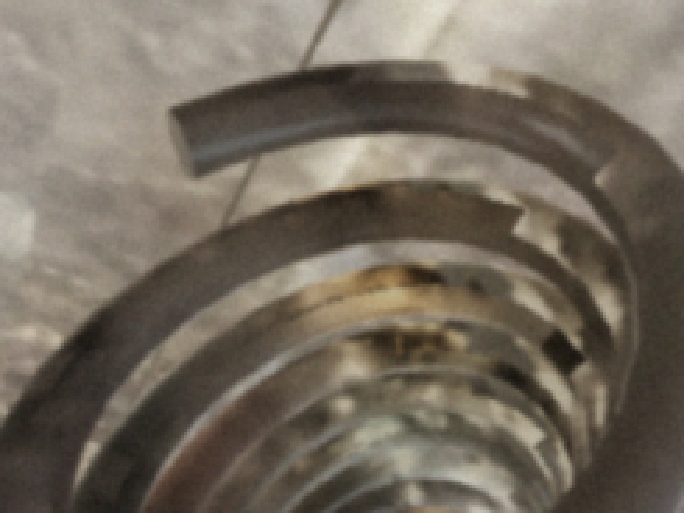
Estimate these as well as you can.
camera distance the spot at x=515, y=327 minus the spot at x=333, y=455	-37 millimetres
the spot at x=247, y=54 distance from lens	258 millimetres
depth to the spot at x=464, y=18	231 millimetres
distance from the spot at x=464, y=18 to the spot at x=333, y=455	160 millimetres
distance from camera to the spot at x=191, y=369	86 millimetres
